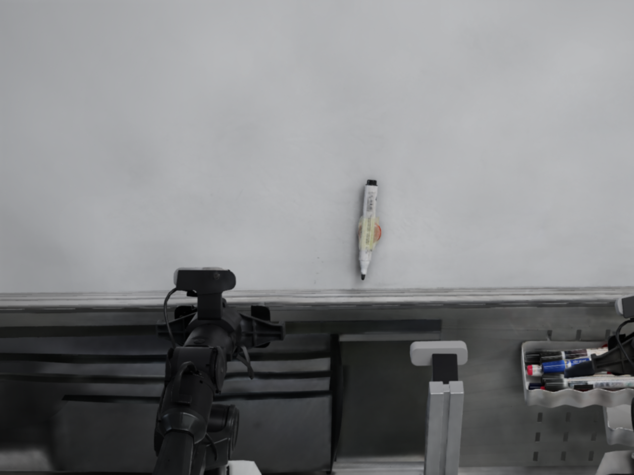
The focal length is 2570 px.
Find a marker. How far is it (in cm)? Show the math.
Location: (367, 223)
Endpoints: (369, 179), (369, 261)
Size in pixels = 261 - 179 = 82 px
Physical size ≈ 10.6 cm
Depth = focal length × physical size / size in pixels = 2570 × 10.6 / 82 = 332.2 cm
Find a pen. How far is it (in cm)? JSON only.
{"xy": [582, 385], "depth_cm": 344.4}
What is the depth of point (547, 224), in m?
3.364
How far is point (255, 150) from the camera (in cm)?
335.3
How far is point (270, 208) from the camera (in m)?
3.356
